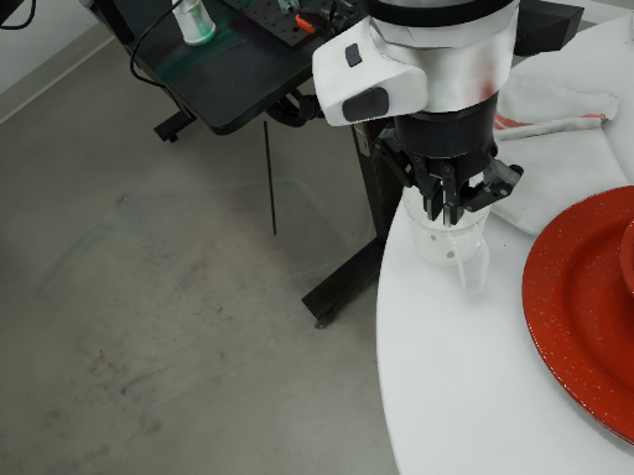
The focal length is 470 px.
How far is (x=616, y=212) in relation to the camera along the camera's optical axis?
0.46m

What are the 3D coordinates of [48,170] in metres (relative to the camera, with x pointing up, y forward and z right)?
(0.274, 1.916, -1.089)

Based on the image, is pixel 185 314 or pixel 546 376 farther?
pixel 185 314

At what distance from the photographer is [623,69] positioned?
0.59 m

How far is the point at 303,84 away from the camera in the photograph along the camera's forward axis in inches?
73.08

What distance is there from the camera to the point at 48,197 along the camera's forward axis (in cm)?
182.7

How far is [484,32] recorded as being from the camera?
0.858 feet

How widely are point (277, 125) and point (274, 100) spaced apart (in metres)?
1.16

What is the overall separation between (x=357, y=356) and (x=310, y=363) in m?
0.13

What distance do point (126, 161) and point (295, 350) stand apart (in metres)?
1.07

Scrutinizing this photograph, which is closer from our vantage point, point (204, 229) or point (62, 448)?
point (62, 448)

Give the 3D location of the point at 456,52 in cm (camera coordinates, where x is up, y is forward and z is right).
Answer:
(10.4, 26.6, 7.9)

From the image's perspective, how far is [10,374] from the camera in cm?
143.1

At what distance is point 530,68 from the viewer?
24.61 inches

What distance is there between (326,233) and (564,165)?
0.98m

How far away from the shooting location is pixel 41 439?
129.5 centimetres

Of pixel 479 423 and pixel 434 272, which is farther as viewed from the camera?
pixel 434 272
